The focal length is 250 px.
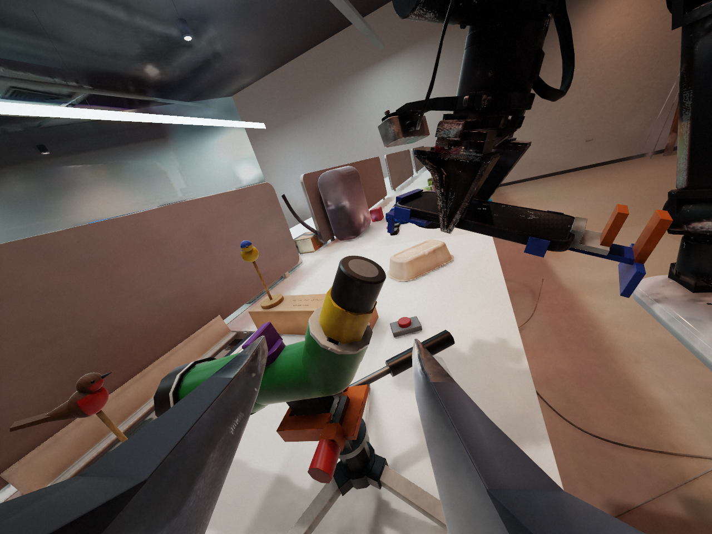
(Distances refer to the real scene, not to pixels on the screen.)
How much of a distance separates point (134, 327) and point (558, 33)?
0.758m

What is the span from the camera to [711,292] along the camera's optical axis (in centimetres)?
35.0

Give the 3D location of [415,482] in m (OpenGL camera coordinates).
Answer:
(0.060, -0.215, -0.247)

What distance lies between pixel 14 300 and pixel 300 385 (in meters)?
0.533

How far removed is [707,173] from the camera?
0.298 meters

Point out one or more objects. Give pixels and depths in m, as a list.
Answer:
- bird figurine (93,398): 0.301 m
- tit (251,253): 0.526 m
- blue bracket (584,240): 0.204 m
- yellow eyepiece (341,312): 0.140 m
- upturned moulded pulp tub (410,263): 0.635 m
- rounded purple-grey container (346,201): 1.107 m

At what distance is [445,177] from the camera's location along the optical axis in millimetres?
222

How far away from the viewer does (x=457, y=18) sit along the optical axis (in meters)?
0.174

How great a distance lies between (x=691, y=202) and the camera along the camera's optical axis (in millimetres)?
324

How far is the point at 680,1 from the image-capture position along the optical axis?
251 millimetres

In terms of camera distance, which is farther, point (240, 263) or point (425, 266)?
point (240, 263)

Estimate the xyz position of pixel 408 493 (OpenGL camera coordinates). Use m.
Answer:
(0.043, -0.187, -0.205)

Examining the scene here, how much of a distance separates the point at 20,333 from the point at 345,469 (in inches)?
21.31

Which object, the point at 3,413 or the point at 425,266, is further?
the point at 425,266

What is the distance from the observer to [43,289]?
40.7 cm

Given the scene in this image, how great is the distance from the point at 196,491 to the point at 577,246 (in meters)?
0.271

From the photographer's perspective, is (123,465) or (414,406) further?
(414,406)

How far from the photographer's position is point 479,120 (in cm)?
20.2
